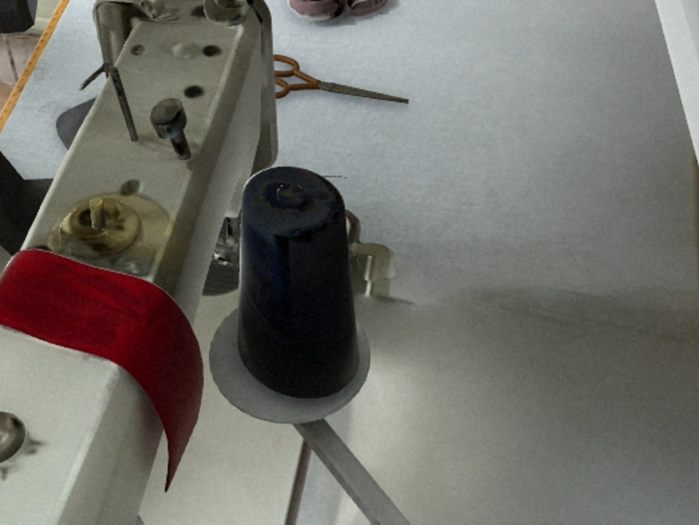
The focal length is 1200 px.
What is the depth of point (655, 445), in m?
0.775
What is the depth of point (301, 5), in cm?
107.6
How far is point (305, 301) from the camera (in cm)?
57.9
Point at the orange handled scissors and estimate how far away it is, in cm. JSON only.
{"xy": [314, 83], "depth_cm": 101.8}
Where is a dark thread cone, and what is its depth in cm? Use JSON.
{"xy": [301, 207], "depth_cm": 55.9}
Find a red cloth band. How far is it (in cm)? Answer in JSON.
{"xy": [125, 331], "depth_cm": 55.2}
